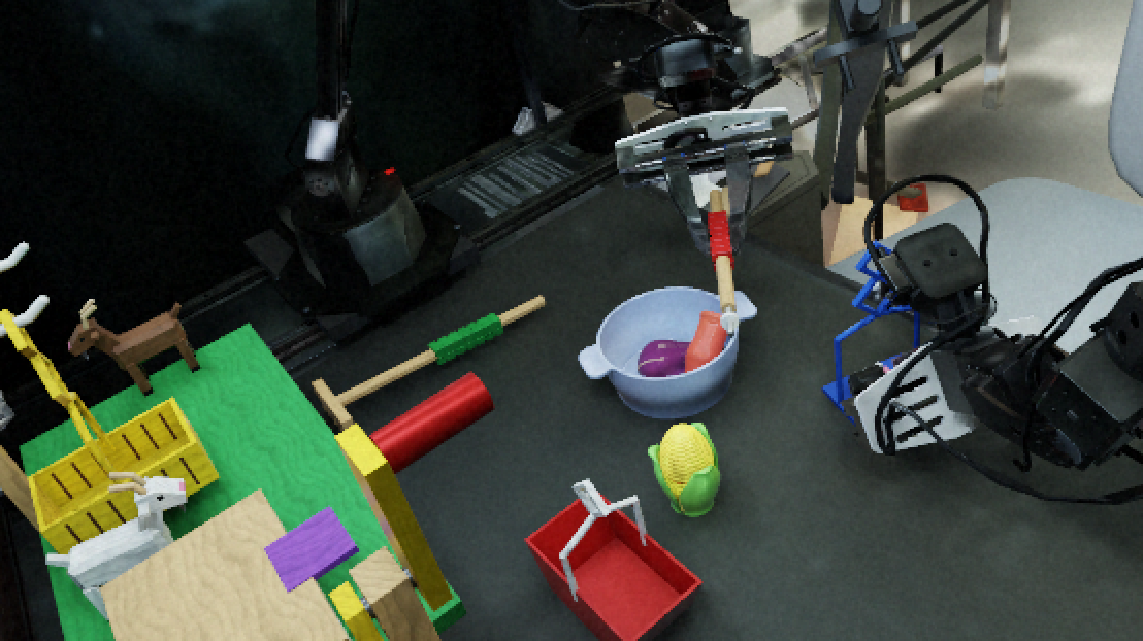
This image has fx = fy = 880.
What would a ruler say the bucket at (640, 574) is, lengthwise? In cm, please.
10.8 cm
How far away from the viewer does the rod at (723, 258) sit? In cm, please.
69.9 cm
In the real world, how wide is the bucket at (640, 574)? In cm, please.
7.5 cm
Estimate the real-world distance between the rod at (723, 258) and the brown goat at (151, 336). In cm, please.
43.7 cm
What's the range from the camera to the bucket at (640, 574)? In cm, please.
62.1 cm
